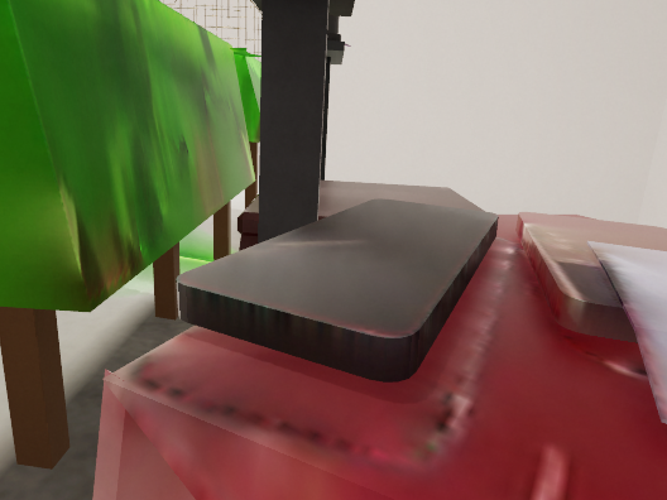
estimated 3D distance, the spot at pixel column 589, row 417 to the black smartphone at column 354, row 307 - 51 millimeters
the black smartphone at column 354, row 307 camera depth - 111 millimeters
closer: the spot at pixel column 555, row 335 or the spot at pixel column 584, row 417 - the spot at pixel column 584, row 417
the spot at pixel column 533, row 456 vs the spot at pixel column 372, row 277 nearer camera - the spot at pixel column 533, row 456
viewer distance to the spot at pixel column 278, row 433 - 82 millimeters
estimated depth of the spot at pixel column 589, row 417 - 92 millimeters
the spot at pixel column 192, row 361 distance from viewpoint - 104 millimeters
